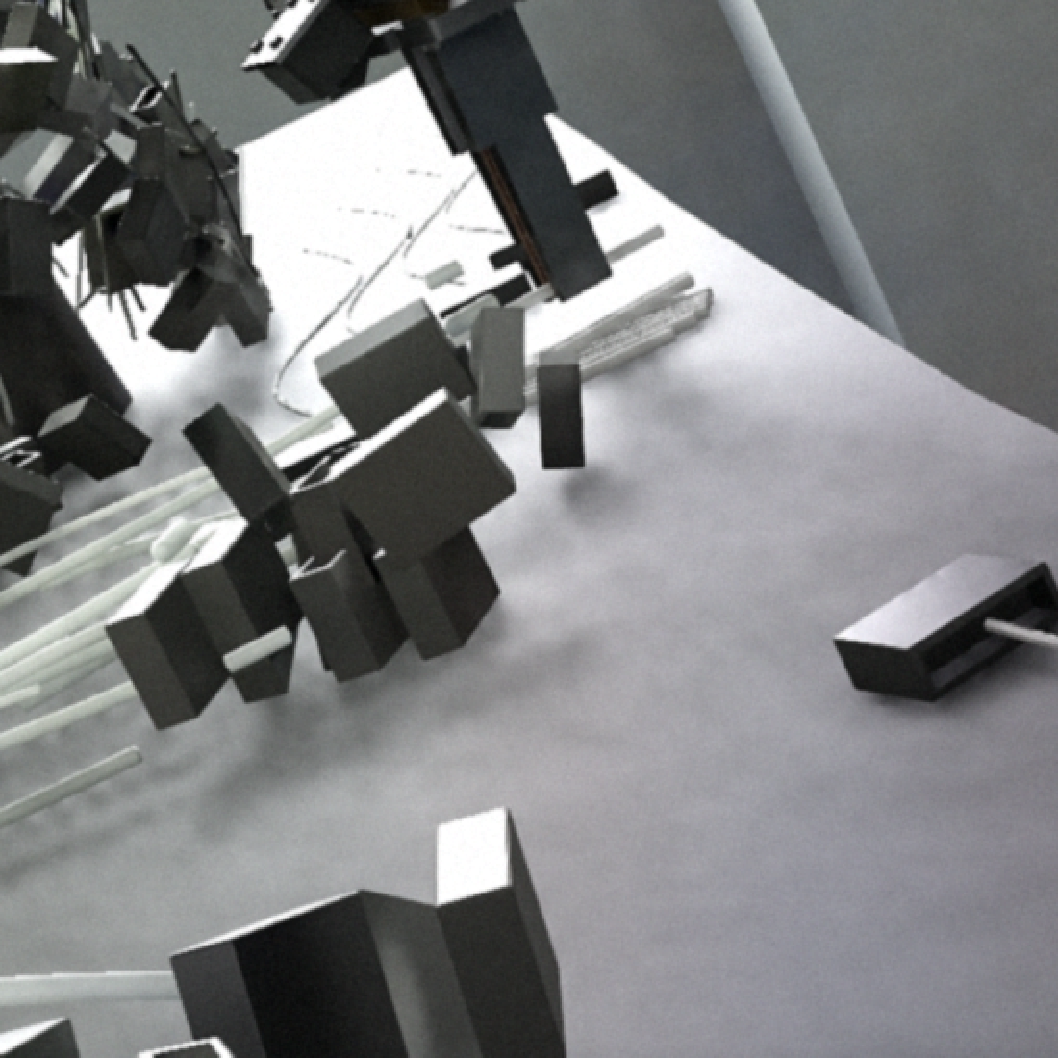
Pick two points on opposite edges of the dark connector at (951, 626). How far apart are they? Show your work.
Physical size ≈ 3.8 cm
Edges: (854, 688), (1048, 565)
Apparent size = sqrt((1048 - 854)^2 + (688 - 565)^2) = 230 px
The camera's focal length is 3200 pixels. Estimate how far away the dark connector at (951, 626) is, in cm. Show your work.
Depth = focal length * physical size / apparent size = 3200 * 3.8 / 230 = 52.9 cm
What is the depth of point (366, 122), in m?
1.67
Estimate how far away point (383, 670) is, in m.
0.67
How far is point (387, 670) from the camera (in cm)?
66.8
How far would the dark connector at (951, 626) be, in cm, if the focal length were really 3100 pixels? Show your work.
Depth = focal length * physical size / apparent size = 3100 * 3.8 / 230 = 51.2 cm
